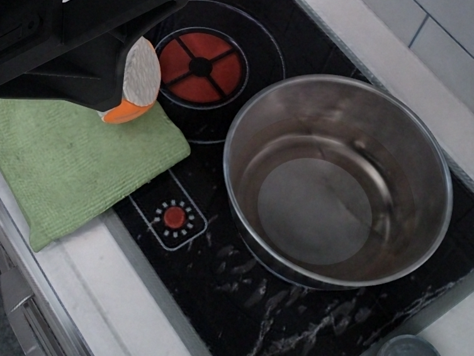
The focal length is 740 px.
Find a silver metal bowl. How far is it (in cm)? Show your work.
Pixel: (316, 220)
Edges: (228, 200), (446, 159)
Size in the image = sqrt((446 - 228)^2 + (200 - 159)^2) = 222 px
Real size: about 11.9 cm
Distance = focal length * real size / size in the image = 740 * 11.9 / 222 = 39.7 cm
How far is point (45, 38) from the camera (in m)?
0.269
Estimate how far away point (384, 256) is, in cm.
40.7
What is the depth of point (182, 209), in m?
0.421
